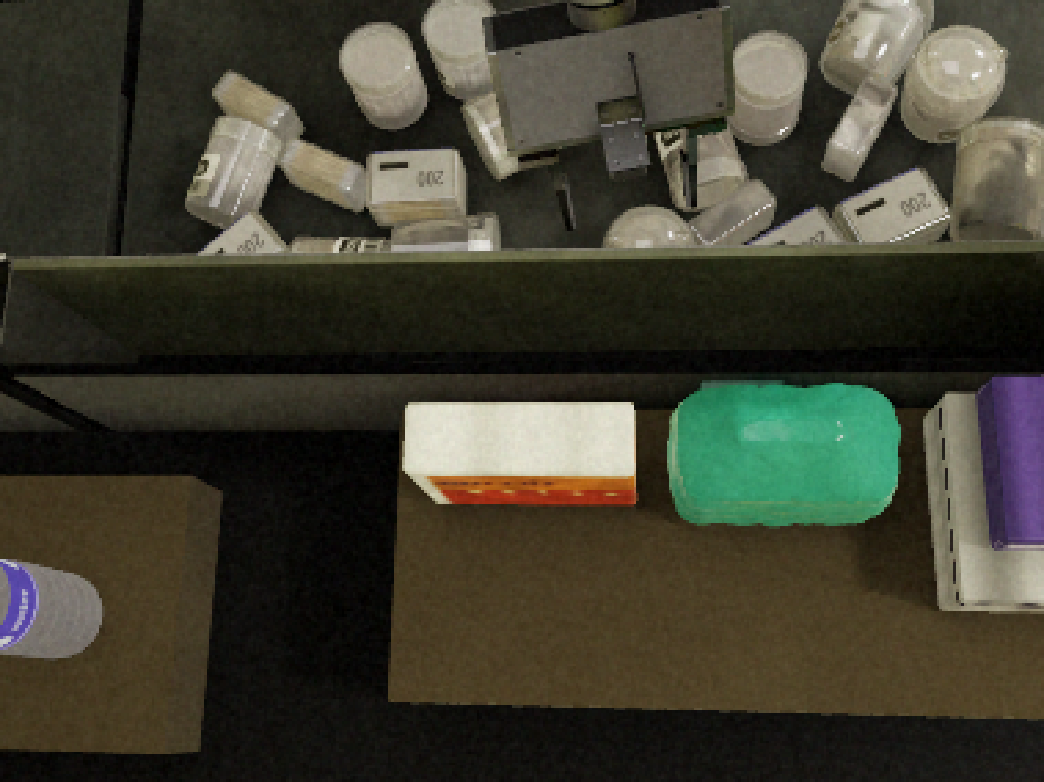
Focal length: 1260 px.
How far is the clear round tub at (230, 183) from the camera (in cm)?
110.2
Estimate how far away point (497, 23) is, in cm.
79.5
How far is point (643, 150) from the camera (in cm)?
80.4
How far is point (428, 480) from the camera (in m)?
0.789
